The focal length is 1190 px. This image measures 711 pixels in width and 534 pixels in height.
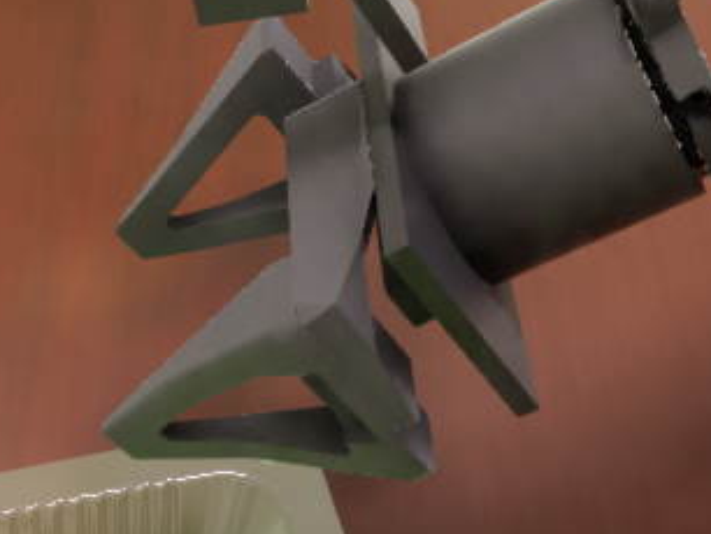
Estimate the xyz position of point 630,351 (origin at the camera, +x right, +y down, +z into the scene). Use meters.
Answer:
(0.112, 0.035, 0.492)

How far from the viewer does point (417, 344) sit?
47.9cm

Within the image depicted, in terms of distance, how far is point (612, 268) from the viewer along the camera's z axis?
0.524 meters

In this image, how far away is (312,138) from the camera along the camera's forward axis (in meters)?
0.283

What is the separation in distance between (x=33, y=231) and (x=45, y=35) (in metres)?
0.136

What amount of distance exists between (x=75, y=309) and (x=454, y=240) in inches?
9.28

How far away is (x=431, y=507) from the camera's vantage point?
0.428 meters

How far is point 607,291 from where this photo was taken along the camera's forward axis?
0.514 m

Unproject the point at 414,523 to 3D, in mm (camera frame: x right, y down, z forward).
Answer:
(21, 91, 422)

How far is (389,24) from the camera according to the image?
9.90 inches

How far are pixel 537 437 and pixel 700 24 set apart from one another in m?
0.313

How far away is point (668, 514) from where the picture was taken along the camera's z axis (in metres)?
0.440

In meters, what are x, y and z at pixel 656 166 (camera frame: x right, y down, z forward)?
(0.065, -0.022, 0.262)

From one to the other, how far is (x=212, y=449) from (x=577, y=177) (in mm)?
113

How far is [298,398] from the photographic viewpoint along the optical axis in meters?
0.453

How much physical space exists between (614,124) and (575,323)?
0.818ft

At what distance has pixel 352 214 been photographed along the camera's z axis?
0.263m
